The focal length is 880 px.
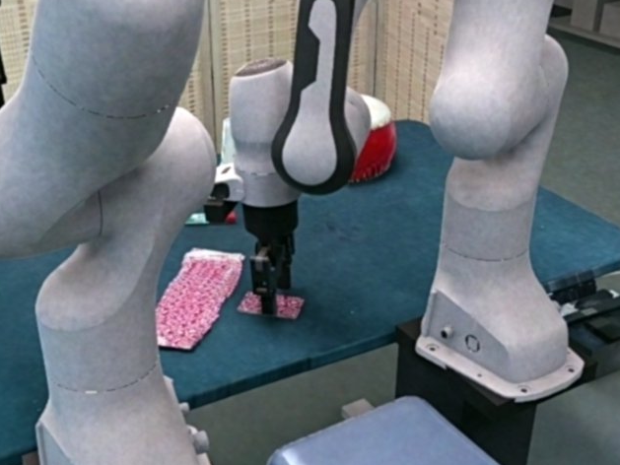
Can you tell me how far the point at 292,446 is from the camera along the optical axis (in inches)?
37.46

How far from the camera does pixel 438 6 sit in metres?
1.99

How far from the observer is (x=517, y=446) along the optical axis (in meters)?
1.22

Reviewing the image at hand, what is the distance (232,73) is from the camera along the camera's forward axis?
6.510 ft

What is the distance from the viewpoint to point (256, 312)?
1245 mm

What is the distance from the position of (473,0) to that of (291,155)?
260 mm

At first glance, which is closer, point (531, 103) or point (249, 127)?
point (531, 103)

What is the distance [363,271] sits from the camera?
4.448ft

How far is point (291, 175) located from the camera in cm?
102.5

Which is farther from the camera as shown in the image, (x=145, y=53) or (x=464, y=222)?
(x=464, y=222)

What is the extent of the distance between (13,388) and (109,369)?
0.33 metres

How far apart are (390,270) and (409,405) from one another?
373 mm

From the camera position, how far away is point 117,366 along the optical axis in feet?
2.70

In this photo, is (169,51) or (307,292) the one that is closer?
(169,51)

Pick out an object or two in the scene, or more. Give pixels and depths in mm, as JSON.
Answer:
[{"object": "pink speckled strip", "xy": [195, 284], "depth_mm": 1314}]

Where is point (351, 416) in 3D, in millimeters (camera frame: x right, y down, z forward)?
(103, 457, 2162)

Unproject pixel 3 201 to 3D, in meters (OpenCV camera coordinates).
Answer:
(-0.239, -0.024, 0.694)

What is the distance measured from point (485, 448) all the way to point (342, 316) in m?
0.27
